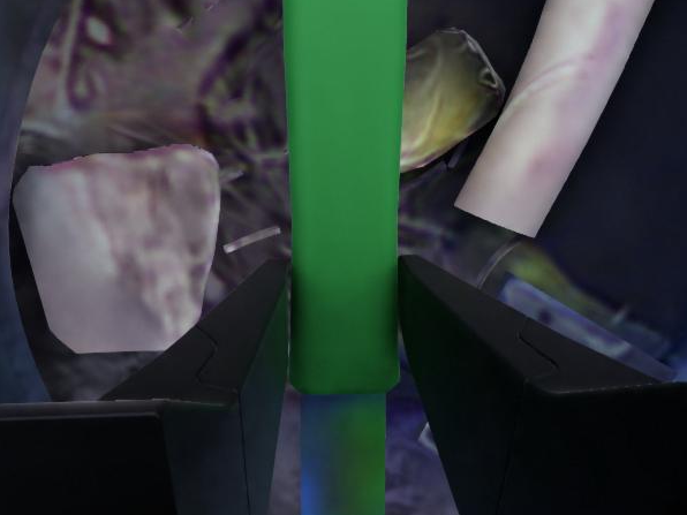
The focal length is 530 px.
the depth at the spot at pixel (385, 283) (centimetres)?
about 10.5 centimetres
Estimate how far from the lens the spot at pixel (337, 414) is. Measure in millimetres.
about 115 millimetres
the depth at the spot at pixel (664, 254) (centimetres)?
about 26.4 centimetres
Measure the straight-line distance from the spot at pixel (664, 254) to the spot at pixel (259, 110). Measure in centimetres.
about 21.3 centimetres
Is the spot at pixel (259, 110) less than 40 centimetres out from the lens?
yes
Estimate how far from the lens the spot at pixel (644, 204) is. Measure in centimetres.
about 26.5 centimetres
